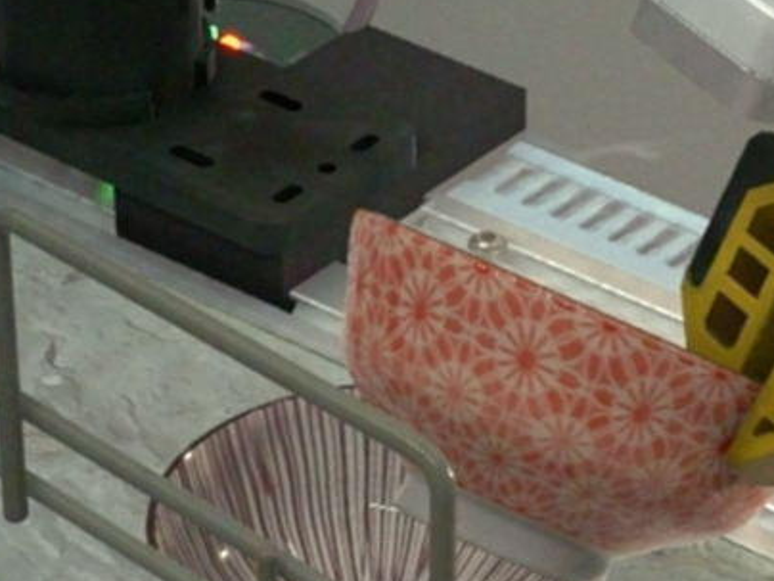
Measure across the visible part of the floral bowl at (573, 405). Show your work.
Physical size ≈ 9.7 cm
Opposite edges: (341, 342), (748, 522)
Size in pixels = sqrt((748 - 341)^2 + (522 - 342)^2) = 445 px
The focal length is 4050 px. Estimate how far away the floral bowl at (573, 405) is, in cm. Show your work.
Depth = focal length * physical size / size in pixels = 4050 * 9.7 / 445 = 88.3 cm
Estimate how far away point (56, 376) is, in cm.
114.4
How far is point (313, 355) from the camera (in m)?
1.16
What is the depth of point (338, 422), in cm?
104.6
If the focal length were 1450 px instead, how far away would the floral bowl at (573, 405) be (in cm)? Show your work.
Depth = focal length * physical size / size in pixels = 1450 * 9.7 / 445 = 31.6 cm
